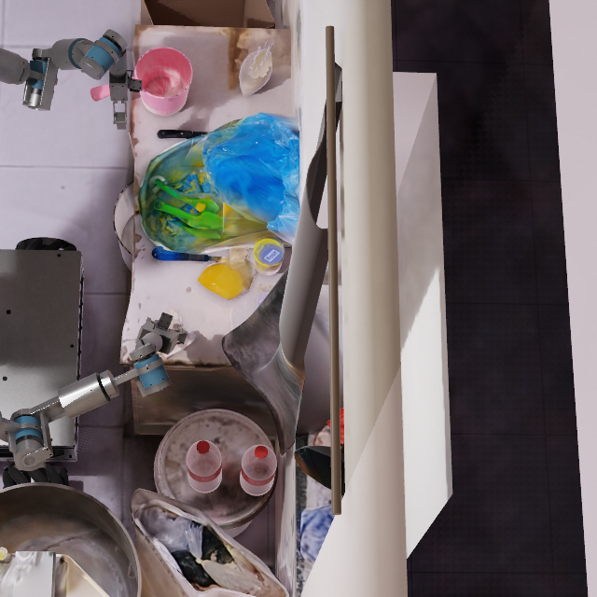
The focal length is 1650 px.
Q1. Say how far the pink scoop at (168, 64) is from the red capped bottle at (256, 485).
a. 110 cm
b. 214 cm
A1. a. 110 cm

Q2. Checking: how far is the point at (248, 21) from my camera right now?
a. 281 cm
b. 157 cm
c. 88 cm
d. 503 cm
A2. d. 503 cm

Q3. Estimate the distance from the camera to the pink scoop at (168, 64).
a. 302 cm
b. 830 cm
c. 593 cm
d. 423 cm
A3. d. 423 cm

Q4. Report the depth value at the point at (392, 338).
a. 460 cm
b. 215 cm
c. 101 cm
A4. b. 215 cm

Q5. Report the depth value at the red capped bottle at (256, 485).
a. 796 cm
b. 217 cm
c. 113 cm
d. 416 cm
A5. d. 416 cm

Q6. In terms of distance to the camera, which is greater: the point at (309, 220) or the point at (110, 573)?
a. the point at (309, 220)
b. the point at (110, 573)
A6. b. the point at (110, 573)

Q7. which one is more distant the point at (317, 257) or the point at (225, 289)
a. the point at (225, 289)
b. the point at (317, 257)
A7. a. the point at (225, 289)

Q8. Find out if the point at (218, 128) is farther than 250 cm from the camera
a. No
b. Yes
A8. b. Yes

